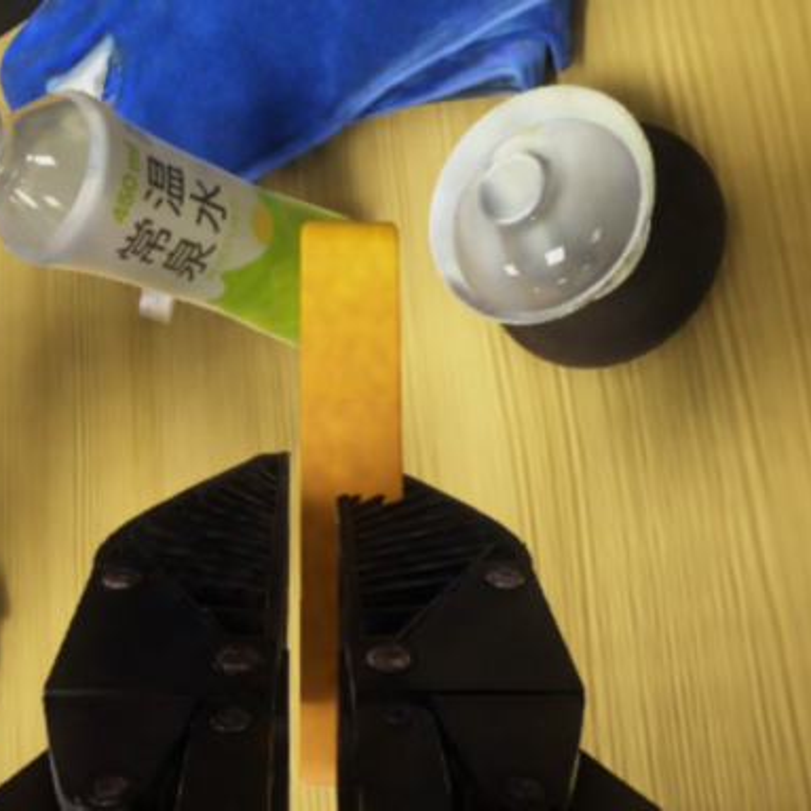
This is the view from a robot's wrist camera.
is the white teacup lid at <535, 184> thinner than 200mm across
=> yep
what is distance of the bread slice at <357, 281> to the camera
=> 167mm
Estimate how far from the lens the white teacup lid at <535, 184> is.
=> 372mm
